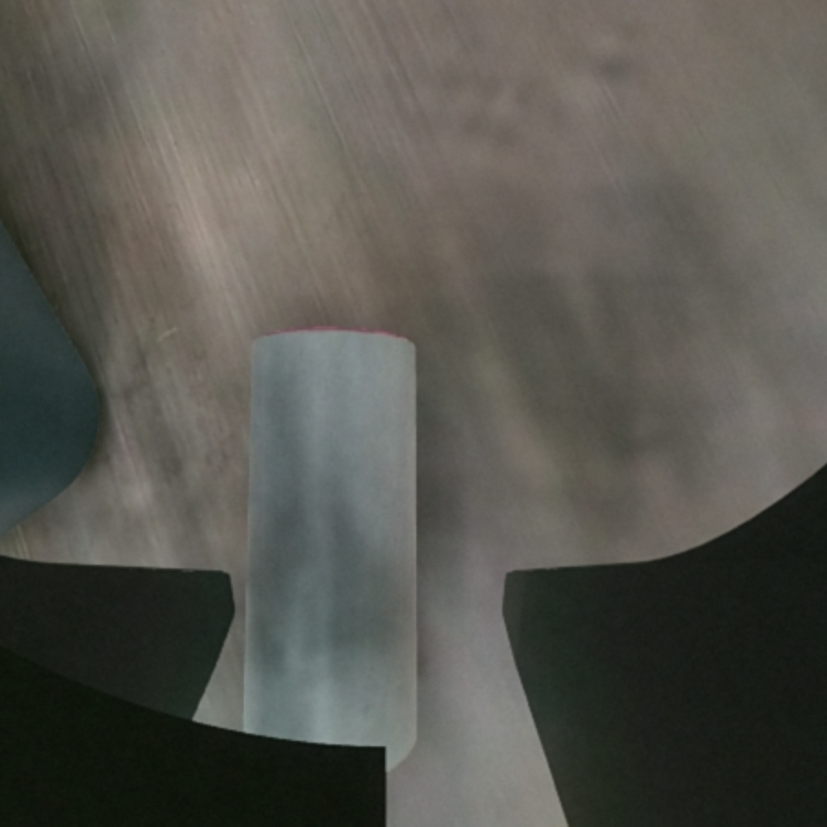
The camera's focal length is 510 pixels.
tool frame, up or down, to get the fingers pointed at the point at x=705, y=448 Up
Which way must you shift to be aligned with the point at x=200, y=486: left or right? Left
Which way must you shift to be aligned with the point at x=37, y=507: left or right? Left
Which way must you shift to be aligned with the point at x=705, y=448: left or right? Right
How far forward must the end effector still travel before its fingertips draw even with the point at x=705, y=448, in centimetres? Approximately 3.6 centimetres
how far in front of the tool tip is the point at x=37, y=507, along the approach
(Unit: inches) Approximately 1.9 inches
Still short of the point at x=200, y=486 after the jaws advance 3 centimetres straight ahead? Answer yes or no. Yes
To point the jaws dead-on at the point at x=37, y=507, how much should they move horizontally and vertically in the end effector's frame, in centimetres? Left 10.8 centimetres, down 1.1 centimetres
